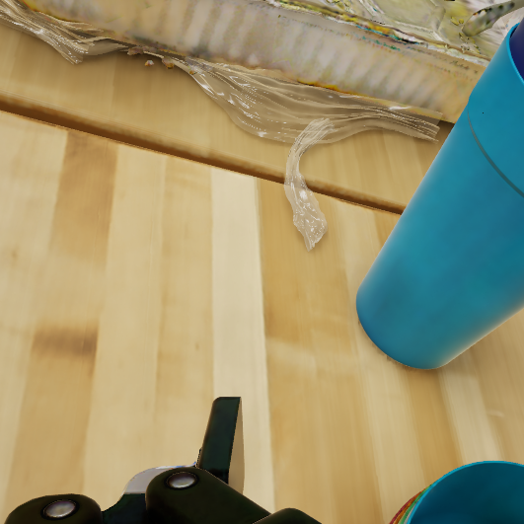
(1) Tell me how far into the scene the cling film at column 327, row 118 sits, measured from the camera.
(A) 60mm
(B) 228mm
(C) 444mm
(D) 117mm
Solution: (C) 444mm
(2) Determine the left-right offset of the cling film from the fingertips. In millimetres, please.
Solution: 5mm left.
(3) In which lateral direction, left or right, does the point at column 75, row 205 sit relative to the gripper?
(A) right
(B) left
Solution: (B) left
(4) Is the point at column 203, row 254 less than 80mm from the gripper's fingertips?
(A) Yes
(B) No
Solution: (B) No
